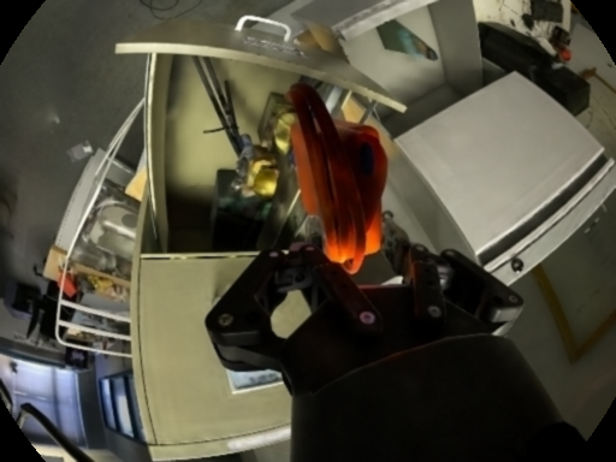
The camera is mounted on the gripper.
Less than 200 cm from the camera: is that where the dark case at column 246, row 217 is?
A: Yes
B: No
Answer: A
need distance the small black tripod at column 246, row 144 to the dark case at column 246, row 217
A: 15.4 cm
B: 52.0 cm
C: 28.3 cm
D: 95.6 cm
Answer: C
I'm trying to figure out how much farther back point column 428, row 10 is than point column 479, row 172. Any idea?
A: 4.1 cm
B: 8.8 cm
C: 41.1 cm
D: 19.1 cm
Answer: B
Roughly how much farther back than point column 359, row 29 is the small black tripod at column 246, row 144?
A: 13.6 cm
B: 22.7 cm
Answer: A
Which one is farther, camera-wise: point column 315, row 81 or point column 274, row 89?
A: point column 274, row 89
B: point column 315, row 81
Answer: A
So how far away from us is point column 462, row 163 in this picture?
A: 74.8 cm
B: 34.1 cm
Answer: B
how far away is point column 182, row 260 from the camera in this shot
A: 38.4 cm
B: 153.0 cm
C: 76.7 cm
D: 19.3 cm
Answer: A
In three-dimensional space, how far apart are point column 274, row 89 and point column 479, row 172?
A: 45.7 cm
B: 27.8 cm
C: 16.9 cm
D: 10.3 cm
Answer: A
